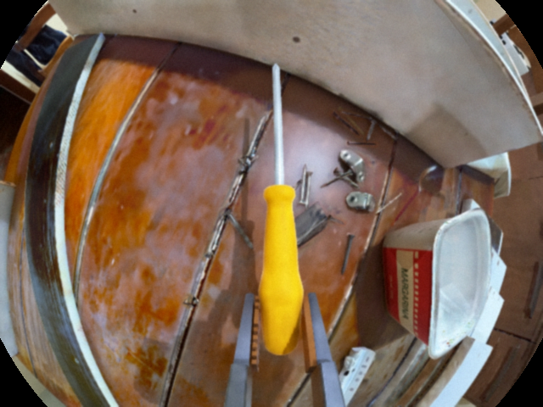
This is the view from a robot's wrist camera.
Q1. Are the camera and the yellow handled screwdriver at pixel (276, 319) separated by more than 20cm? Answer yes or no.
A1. No

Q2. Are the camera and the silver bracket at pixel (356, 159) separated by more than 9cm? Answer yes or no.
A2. Yes

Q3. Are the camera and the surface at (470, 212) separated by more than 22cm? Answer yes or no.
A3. No

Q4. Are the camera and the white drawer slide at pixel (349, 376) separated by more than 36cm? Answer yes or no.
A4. No

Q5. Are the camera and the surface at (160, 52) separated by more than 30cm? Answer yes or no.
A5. No

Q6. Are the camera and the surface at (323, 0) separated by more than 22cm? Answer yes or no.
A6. No

